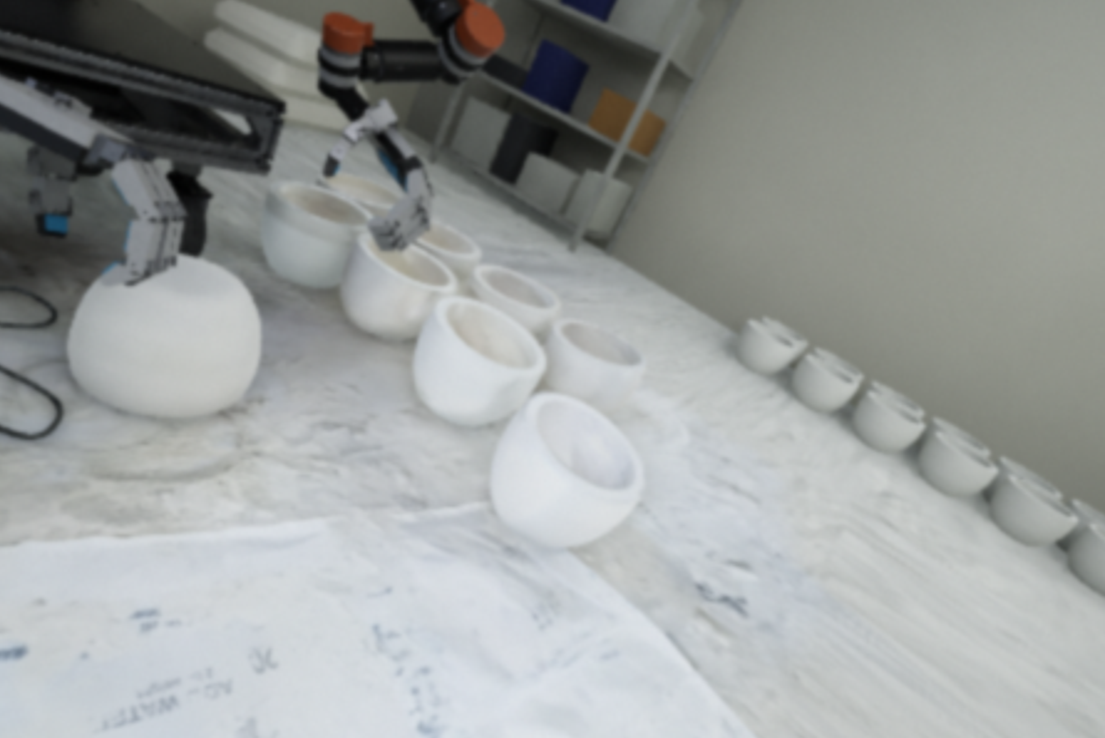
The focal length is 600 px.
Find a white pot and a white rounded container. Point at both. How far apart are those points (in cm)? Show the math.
White pot: pixel (562, 438), depth ≈ 100.7 cm
White rounded container: pixel (140, 329), depth ≈ 74.3 cm
Difference in the image plane ≈ 55.0 cm
Depth difference = 100.7 − 74.3 = 26.4 cm
Distance = √(difference in the image plane² + depth difference²) = √(55.0² + 26.4²) = 61.0 cm
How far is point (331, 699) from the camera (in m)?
0.576
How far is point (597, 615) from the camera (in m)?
0.835
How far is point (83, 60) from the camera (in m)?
0.798
